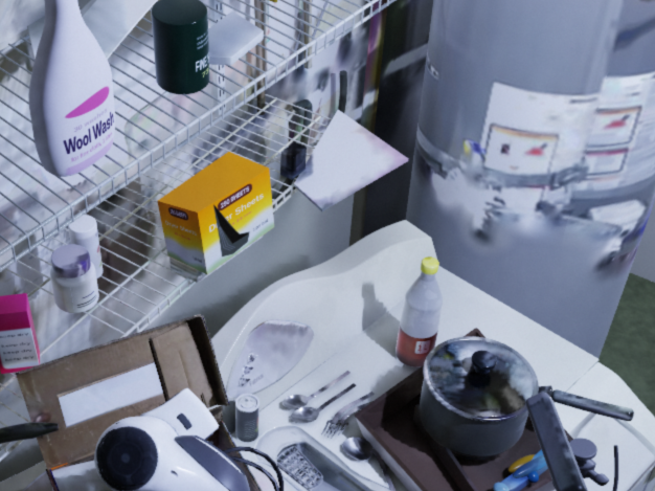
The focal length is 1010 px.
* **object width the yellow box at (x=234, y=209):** 0.15 metres.
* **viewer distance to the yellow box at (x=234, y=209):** 1.71 metres.
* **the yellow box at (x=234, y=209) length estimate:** 0.22 metres.
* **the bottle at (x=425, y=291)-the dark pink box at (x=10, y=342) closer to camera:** The dark pink box.
